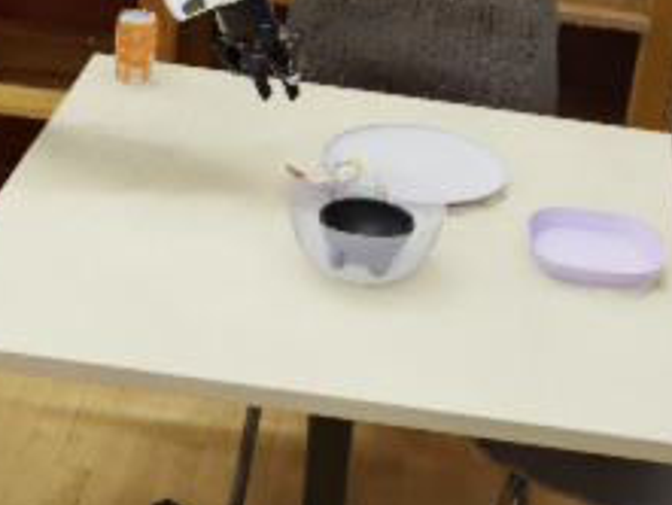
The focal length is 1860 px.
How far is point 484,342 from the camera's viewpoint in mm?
2221

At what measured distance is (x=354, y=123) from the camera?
2773 millimetres

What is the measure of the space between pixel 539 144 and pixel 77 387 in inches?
41.41

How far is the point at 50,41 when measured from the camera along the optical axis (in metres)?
3.593

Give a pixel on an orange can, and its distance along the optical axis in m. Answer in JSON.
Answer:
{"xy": [132, 31], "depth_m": 2.764}

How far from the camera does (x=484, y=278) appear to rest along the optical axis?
7.769ft

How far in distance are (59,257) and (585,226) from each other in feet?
2.321

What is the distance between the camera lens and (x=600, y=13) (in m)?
3.101

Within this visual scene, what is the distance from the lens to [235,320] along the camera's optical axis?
2.208m

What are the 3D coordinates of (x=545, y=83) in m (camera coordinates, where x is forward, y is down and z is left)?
(2.996, -0.274, -0.341)

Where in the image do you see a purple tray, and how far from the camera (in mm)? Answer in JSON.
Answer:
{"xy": [588, 238], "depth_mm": 2491}

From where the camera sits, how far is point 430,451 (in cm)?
328.8

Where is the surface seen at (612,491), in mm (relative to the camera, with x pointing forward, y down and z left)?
(2466, 317, -368)

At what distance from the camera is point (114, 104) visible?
2.740m

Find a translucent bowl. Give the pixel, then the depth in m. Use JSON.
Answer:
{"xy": [369, 260], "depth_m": 2.261}

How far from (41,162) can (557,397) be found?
32.42 inches
